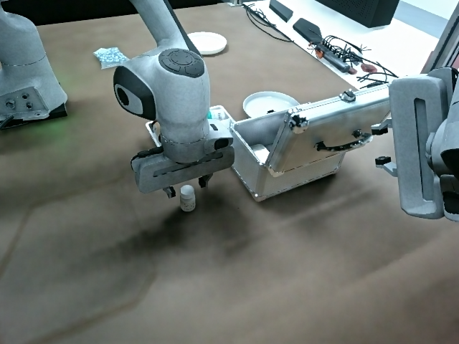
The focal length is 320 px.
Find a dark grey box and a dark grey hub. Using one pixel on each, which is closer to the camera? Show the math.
Dark grey box: at (302, 27), depth ≈ 149.8 cm
Dark grey hub: at (337, 61), depth ≈ 123.1 cm
Compare the depths: 123.1 < 149.8
Closer: dark grey hub
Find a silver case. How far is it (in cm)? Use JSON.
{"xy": [294, 158], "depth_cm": 60.4}
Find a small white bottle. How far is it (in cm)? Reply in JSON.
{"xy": [187, 207], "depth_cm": 70.5}
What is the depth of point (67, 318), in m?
0.54
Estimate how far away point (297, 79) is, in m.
1.18
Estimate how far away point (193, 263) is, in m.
0.63
